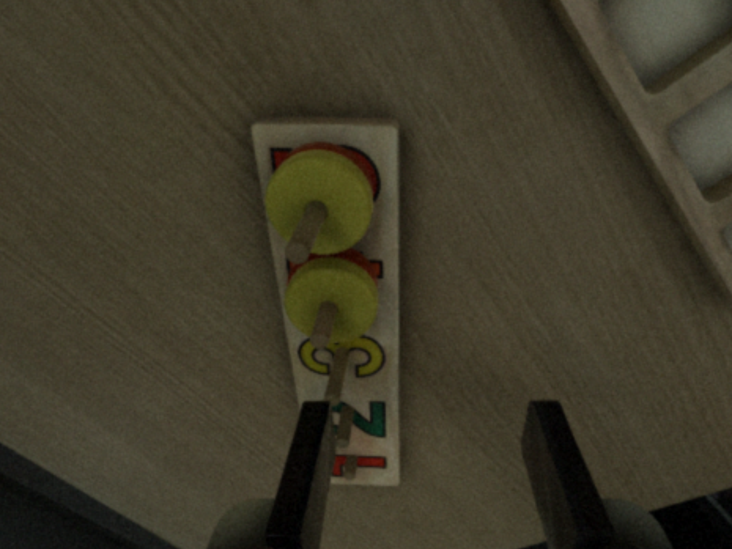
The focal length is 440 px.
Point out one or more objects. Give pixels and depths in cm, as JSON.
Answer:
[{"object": "yellow disc", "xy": [317, 184], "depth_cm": 14.9}]

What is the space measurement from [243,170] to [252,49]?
0.152ft

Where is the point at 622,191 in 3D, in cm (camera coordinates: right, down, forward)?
(10.5, -3.4, 17.0)

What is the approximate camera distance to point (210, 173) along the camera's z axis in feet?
0.62

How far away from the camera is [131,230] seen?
0.21m

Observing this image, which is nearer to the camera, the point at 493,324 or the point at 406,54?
the point at 406,54

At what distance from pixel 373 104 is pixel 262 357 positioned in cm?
14.4

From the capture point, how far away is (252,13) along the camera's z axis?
0.508ft

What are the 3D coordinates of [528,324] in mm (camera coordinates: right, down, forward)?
(80, 25, 211)

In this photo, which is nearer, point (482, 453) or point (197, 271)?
point (197, 271)

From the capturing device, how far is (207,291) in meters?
0.22

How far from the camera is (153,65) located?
0.17 metres

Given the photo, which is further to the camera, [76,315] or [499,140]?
[76,315]

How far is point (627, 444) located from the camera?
0.814 ft

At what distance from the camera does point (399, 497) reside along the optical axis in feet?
0.98

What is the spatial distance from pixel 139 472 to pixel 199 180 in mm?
222

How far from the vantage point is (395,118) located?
16.7 cm

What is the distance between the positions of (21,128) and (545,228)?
0.22 m
